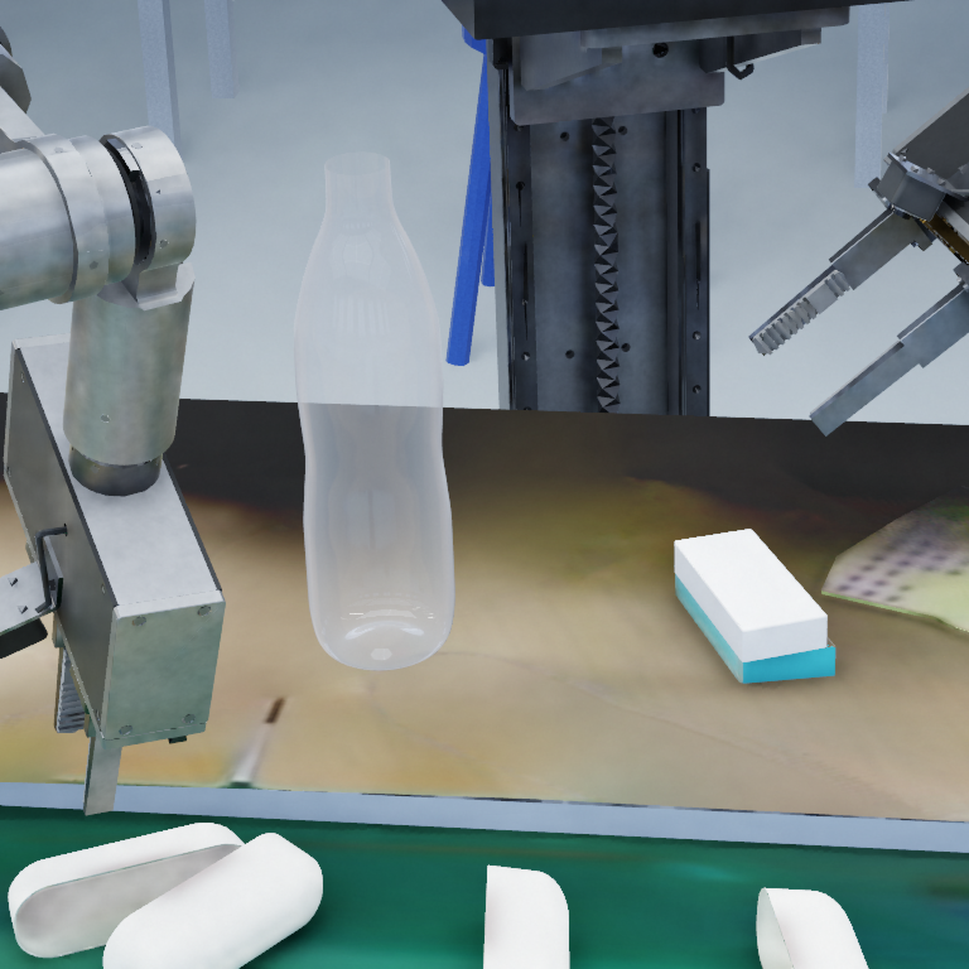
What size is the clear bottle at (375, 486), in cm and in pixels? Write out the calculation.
Actual size ≈ 26.1 cm
Endpoints: (356, 152), (386, 669)
Apparent size = √((386 - 356)² + (669 - 152)²) = 518 px
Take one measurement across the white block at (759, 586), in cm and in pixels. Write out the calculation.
Actual size ≈ 4.9 cm
Endpoints: (713, 622), (785, 567)
Apparent size = √((785 - 713)² + (622 - 567)²) = 91 px
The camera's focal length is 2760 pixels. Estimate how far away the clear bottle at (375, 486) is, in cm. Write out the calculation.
Depth = focal length · actual size / apparent size = 2760 · 26.1 / 518 = 139.1 cm
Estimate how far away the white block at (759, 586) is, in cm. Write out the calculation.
Depth = focal length · actual size / apparent size = 2760 · 4.9 / 91 = 148.6 cm
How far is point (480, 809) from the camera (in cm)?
130.5
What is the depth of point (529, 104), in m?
1.741
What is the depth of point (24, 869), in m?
1.222
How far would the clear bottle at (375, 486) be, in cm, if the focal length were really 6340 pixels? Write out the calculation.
Depth = focal length · actual size / apparent size = 6340 · 26.1 / 518 = 319.4 cm
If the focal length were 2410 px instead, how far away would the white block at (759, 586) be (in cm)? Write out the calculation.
Depth = focal length · actual size / apparent size = 2410 · 4.9 / 91 = 129.8 cm
